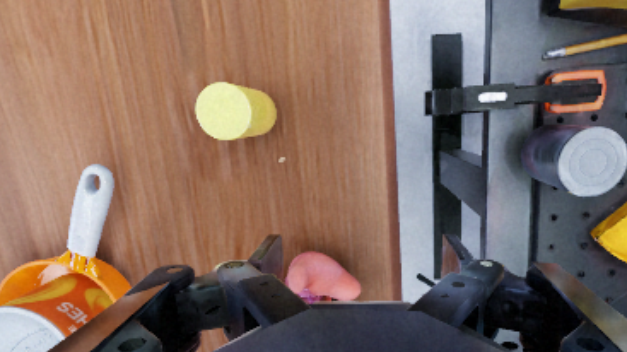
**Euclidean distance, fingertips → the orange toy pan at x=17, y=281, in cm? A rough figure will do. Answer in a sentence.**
From the end effector fingertips to the orange toy pan at x=17, y=281 it is 26 cm.

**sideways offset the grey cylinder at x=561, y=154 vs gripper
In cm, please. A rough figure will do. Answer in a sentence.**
Compared with the fingertips, the grey cylinder at x=561, y=154 sits off to the side by 12 cm right.

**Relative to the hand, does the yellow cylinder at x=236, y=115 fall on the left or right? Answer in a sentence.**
Relative to the end effector, the yellow cylinder at x=236, y=115 falls on the left.

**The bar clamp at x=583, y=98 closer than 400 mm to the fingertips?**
Yes

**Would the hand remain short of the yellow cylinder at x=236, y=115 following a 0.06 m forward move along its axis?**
No

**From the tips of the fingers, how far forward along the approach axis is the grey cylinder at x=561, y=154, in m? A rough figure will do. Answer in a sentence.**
The approach depth from the fingertips to the grey cylinder at x=561, y=154 is about 0.06 m.

